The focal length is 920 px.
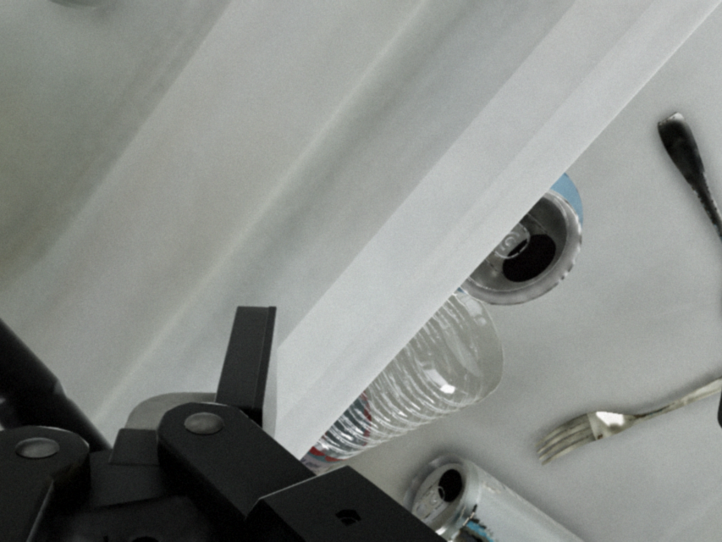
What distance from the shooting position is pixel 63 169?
1.272ft

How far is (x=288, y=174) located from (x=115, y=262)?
0.357ft

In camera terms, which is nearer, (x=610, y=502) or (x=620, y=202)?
(x=620, y=202)

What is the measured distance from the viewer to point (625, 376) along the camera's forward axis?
1.861 feet

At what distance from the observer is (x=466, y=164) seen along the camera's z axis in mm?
200

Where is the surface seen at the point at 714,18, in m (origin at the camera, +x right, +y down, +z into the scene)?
(0.174, -0.125, 0.459)

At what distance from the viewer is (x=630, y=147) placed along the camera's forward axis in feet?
1.607

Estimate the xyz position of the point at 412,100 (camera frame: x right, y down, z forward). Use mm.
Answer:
(11, -36, 195)

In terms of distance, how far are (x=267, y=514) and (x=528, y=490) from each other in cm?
53.7

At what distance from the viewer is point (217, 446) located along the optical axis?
0.107 metres

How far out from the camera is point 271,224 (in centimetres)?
20.9

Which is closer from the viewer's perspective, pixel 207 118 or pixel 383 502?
pixel 383 502

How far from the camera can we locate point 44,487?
99 mm

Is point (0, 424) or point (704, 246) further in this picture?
point (704, 246)

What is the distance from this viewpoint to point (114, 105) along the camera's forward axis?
0.377 m

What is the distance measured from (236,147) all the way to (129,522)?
0.549 ft

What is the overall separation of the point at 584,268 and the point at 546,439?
0.377 feet

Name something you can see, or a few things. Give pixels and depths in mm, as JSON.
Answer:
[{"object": "silver utensil", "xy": [621, 421], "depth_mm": 571}]
